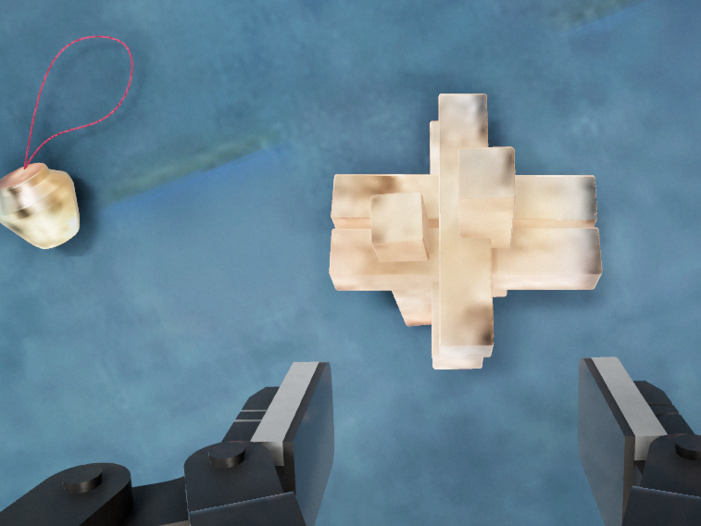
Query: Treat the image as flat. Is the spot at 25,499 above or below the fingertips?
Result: Below.
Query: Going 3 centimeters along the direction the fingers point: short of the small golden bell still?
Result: Yes.
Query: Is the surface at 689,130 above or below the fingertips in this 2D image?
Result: Above.
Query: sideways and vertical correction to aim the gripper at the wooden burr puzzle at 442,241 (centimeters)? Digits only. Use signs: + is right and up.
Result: [-0.3, 2.2]
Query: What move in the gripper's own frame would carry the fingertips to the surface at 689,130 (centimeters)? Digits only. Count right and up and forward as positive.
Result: [7.5, 4.7, 10.4]
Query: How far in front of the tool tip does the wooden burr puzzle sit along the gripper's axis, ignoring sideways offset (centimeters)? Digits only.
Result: 5.6
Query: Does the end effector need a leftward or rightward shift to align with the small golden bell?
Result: left
